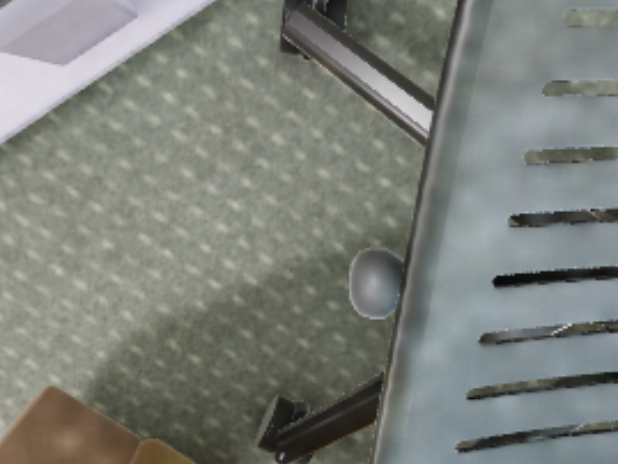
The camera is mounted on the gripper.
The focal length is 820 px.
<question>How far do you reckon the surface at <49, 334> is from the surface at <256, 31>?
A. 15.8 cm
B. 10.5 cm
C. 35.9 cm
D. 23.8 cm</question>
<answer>C</answer>
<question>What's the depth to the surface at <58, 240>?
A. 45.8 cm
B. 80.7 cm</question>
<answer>B</answer>
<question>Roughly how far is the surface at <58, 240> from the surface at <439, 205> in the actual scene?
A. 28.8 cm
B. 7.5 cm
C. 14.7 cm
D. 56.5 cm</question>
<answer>D</answer>
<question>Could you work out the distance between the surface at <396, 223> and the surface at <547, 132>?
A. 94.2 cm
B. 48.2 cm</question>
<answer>B</answer>
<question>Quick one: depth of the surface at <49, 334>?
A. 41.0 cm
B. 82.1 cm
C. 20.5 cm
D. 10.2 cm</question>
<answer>B</answer>
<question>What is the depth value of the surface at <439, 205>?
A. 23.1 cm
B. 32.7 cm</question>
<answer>B</answer>
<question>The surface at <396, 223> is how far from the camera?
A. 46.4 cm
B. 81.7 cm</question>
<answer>B</answer>
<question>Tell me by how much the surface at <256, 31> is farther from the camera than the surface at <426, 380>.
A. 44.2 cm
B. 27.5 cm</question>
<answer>A</answer>
